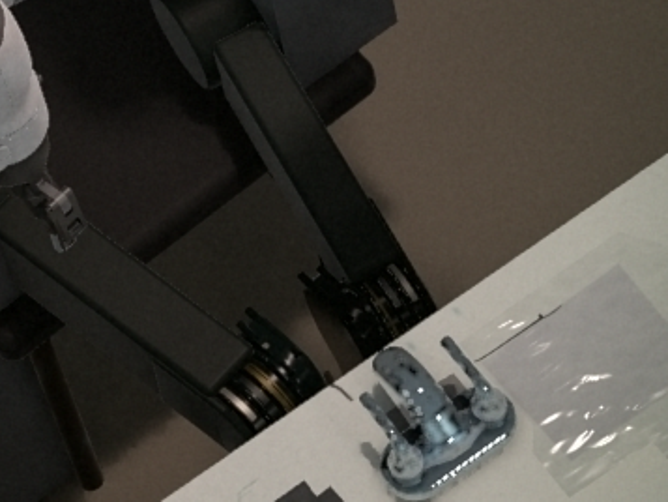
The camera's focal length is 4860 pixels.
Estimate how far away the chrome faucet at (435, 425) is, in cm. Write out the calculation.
Physical size ≈ 14.0 cm
Opposite edges: (383, 350), (467, 471)
Size in pixels = sqrt((467 - 383)^2 + (471 - 350)^2) = 147 px
Depth = focal length * physical size / size in pixels = 4860 * 14.0 / 147 = 462.9 cm
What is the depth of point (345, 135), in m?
5.634
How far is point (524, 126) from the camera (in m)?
5.602
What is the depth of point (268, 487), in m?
4.606
